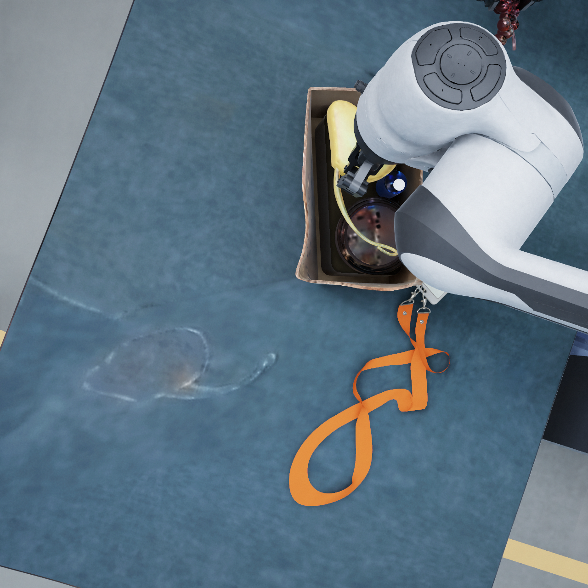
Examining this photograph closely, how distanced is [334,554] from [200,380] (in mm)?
289

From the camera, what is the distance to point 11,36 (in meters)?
1.91

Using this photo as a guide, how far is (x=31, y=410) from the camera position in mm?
1172

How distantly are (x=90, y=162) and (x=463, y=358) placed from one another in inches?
21.80

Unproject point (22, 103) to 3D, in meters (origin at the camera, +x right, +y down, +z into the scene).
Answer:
(-0.559, -0.393, 1.913)

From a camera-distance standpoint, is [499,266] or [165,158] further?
[165,158]

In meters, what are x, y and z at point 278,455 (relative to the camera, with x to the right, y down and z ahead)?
(-0.020, 0.211, 1.211)

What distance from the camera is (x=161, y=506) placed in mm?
1190

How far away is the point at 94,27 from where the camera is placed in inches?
76.24

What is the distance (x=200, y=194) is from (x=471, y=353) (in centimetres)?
41.9

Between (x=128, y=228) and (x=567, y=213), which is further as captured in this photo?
(x=567, y=213)

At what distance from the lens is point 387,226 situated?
1.11m

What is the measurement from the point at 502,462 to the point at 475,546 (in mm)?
117

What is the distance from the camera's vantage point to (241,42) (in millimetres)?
1219

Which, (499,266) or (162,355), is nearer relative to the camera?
(499,266)

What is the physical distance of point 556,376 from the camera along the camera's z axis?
1264 millimetres

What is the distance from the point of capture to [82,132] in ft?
6.32
